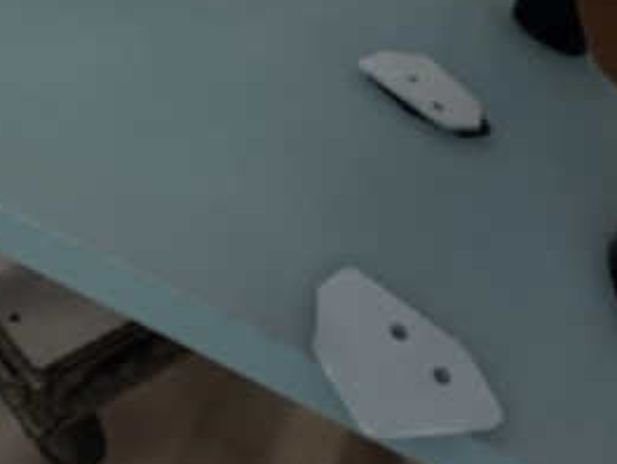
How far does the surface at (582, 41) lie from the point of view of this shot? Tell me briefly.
The depth of the surface at (582, 41) is 50.0 centimetres.
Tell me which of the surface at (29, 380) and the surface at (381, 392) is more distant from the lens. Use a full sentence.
Depth comparison of the surface at (29, 380) and the surface at (381, 392): the farther is the surface at (29, 380).
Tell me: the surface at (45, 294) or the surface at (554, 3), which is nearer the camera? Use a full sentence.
From the camera's viewpoint, the closer of the surface at (45, 294) and the surface at (554, 3) is the surface at (554, 3).
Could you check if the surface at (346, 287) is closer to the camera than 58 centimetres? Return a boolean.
true
